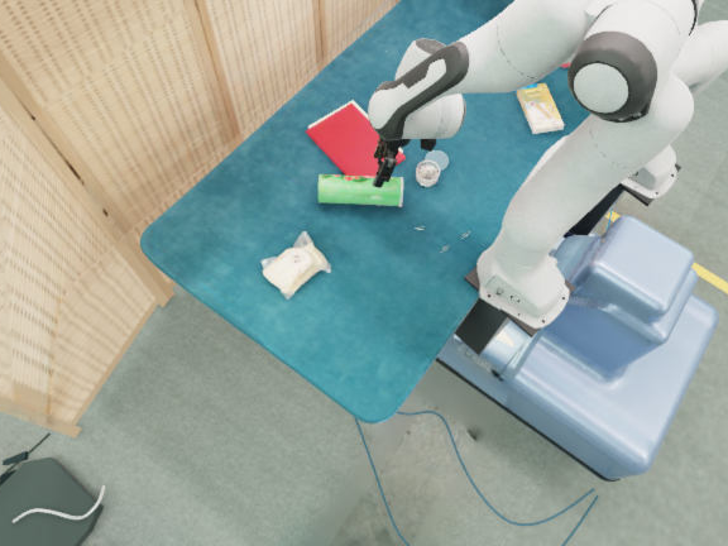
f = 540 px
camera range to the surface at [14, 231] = 1.23 meters
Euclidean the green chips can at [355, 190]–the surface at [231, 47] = 0.57 meters
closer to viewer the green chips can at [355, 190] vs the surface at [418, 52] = the surface at [418, 52]
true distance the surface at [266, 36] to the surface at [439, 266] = 0.87 meters
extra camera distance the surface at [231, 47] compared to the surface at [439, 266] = 0.21 meters
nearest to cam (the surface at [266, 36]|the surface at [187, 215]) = the surface at [187, 215]
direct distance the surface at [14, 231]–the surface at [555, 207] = 1.13 meters
